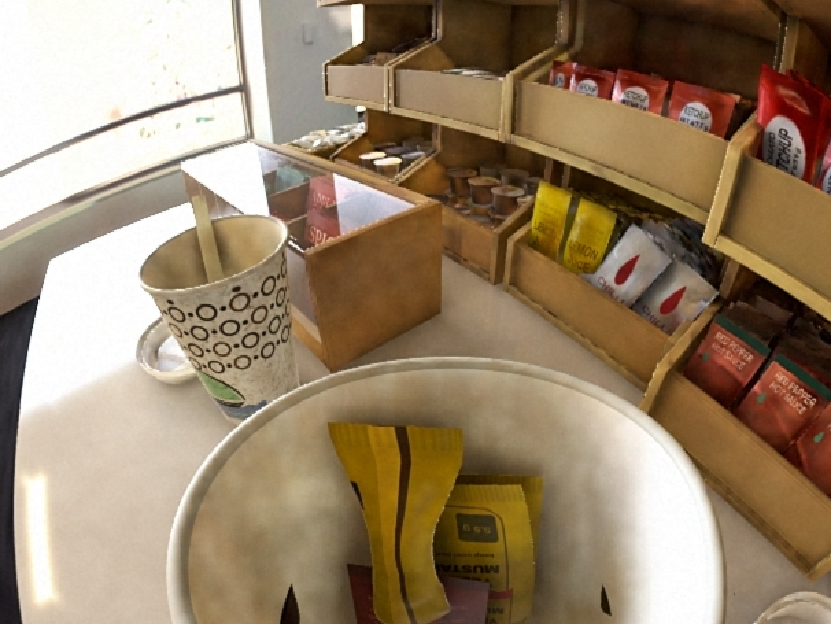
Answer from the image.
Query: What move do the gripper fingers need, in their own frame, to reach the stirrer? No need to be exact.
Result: 0.14 metres left, 0.05 metres up and 0.18 metres forward to get there.
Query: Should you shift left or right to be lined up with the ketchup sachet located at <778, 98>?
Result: I'm going with right.
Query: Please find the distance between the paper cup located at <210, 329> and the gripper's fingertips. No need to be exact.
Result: The fingertips are 0.16 metres from the paper cup located at <210, 329>.
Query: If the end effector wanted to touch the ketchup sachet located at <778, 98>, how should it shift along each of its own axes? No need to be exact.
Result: Using the gripper's own axes, the move from the fingertips to the ketchup sachet located at <778, 98> is 0.16 metres right, 0.14 metres up and 0.11 metres forward.
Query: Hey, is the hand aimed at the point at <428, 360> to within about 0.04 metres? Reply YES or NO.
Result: NO
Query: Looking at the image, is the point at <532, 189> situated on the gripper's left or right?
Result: Right for the point at <532, 189>.
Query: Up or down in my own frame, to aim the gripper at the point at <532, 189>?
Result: In the tool frame, the vertical direction toward the point at <532, 189> is up.
